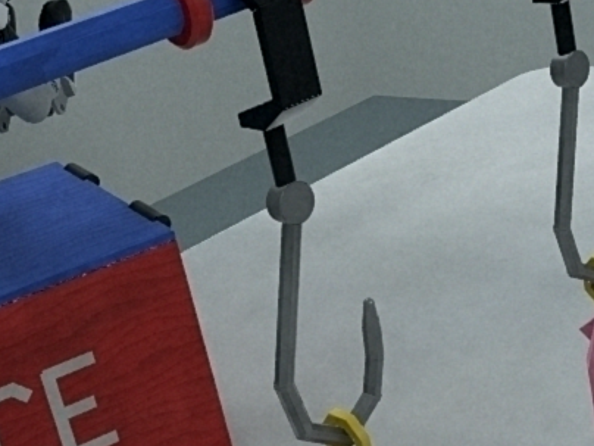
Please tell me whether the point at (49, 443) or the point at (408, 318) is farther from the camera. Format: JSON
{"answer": "point at (408, 318)"}
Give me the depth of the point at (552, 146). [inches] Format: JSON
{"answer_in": 28.9}
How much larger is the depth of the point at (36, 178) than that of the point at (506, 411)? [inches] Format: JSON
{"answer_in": 3.0}
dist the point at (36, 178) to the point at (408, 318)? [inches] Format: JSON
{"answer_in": 6.3}
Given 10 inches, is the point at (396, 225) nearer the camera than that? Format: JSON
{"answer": false}
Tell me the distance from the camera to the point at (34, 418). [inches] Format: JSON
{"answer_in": 18.0}
